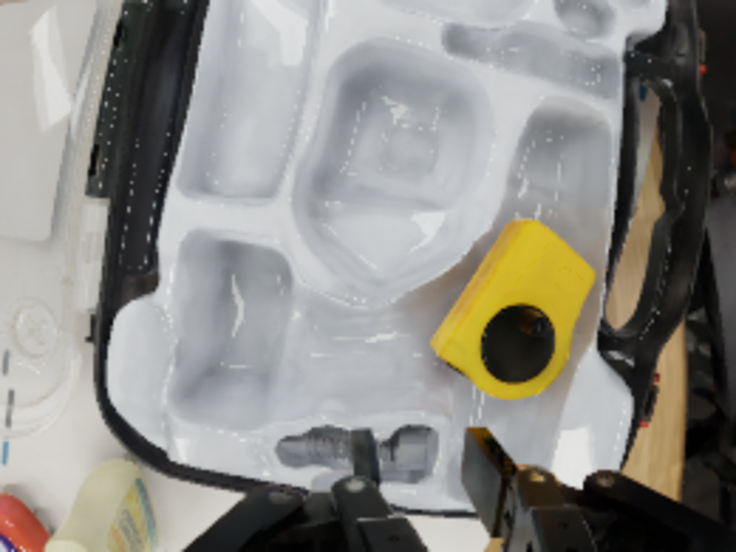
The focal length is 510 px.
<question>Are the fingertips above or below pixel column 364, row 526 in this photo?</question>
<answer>above</answer>
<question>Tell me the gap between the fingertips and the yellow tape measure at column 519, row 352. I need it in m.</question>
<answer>approximately 0.054 m</answer>
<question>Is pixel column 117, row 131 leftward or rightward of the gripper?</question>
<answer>left</answer>
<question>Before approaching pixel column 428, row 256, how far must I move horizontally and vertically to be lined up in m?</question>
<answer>right by 0.006 m; up by 0.065 m</answer>
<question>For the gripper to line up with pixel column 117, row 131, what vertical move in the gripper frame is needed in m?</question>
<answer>up by 0.112 m</answer>
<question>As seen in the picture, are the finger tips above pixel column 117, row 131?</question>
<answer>no</answer>
